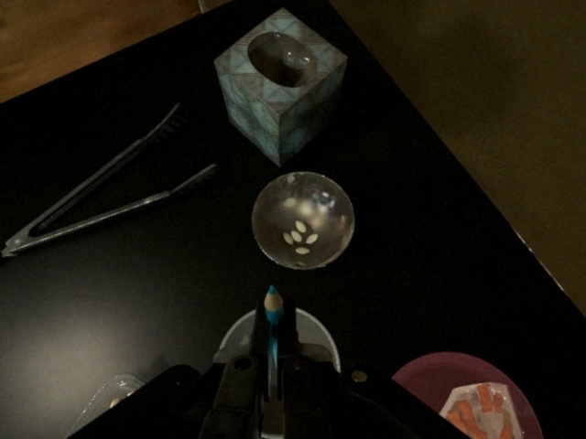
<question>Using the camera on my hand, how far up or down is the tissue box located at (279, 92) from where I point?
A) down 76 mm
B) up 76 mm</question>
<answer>B)</answer>
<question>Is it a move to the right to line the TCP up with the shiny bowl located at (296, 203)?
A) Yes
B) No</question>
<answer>A)</answer>
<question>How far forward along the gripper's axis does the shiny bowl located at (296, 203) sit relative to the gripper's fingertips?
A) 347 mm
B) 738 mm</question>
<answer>A)</answer>
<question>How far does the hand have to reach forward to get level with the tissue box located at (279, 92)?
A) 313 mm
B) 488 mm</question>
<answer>A)</answer>
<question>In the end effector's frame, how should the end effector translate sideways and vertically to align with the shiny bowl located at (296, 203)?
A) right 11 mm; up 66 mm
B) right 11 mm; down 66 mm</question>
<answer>B)</answer>
